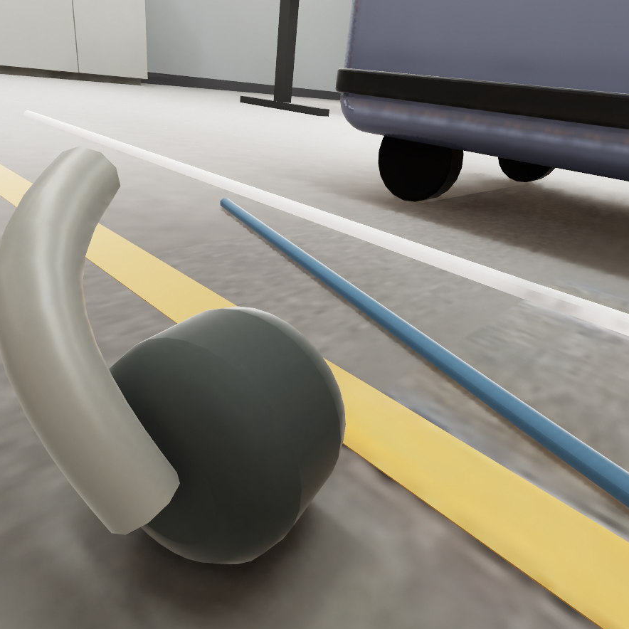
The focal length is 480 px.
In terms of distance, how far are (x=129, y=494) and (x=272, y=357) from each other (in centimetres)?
5.0

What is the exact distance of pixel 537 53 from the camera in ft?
1.594

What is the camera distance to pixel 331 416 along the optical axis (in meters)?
0.146

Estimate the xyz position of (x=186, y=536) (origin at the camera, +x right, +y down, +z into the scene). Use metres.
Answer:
(-0.036, 0.063, 0.137)

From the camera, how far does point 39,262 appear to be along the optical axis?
112mm

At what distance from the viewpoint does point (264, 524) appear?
0.127 m

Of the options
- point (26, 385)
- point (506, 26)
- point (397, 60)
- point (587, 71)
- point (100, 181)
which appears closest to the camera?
point (26, 385)

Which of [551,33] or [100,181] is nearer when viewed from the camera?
[100,181]

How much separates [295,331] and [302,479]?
4.6 cm

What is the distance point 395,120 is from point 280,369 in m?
0.563

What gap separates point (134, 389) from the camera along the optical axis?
12.8 cm

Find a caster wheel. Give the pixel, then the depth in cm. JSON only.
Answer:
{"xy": [230, 449], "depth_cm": 12.0}

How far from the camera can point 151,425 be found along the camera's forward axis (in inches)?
4.99

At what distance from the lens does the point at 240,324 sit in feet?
0.477

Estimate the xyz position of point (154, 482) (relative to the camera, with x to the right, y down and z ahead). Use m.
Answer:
(-0.038, 0.040, 0.115)

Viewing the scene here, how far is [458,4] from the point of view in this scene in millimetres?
524

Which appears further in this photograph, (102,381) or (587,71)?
(587,71)

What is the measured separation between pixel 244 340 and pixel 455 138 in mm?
528
